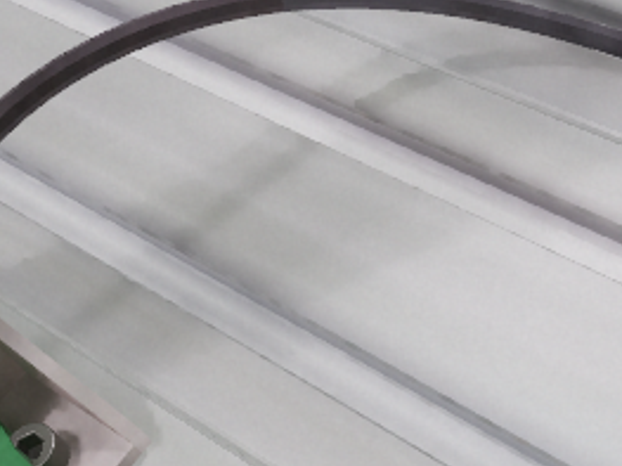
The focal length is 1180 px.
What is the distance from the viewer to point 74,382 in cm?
21.2

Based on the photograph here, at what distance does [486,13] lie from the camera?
238 mm

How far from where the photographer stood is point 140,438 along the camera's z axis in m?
0.21

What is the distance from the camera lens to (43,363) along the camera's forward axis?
0.691 ft

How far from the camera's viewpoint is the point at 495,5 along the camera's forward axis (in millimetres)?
238

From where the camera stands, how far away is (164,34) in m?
0.23
